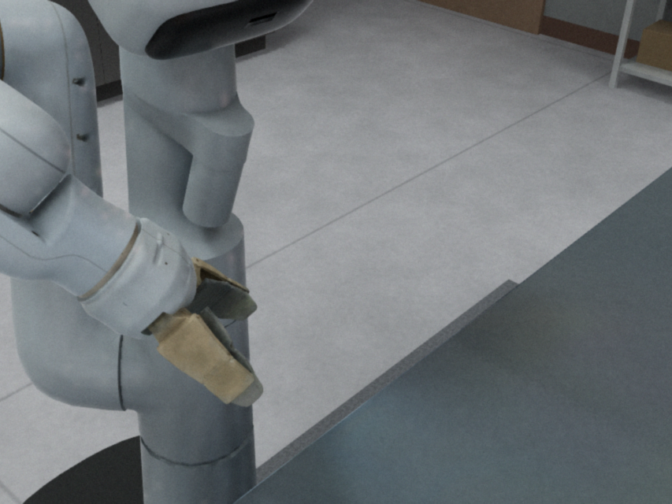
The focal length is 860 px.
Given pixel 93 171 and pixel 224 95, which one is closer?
pixel 224 95

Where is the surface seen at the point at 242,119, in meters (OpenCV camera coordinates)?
(-0.097, -0.138, 0.891)

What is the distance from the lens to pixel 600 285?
1134mm

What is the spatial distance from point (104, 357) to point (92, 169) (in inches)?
9.11

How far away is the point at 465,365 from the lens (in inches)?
38.92

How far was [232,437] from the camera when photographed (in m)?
1.14

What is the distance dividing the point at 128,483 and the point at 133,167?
2.697 ft

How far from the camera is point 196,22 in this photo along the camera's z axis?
0.71 metres

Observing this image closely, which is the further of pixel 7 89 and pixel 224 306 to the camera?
pixel 224 306

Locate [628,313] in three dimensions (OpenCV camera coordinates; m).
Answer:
(0.372, 0.078, 1.084)

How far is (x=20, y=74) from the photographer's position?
0.95 m

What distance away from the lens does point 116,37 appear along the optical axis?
72.6 cm

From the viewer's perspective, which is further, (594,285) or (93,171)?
(594,285)

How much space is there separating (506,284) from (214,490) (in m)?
1.65

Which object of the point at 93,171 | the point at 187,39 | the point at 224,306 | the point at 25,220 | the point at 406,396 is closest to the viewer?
the point at 25,220

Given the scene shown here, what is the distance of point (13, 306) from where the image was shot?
42.01 inches

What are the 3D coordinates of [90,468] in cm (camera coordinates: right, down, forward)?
(-45.9, 40.4, 161.2)

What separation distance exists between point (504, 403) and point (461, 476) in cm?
12.3

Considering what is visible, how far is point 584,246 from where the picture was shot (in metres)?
1.22

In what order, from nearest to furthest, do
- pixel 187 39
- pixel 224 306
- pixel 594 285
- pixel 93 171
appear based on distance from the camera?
pixel 187 39, pixel 224 306, pixel 93 171, pixel 594 285

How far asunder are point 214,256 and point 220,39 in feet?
0.95

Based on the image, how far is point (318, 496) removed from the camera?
0.82 m

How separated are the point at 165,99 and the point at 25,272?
27.8 cm
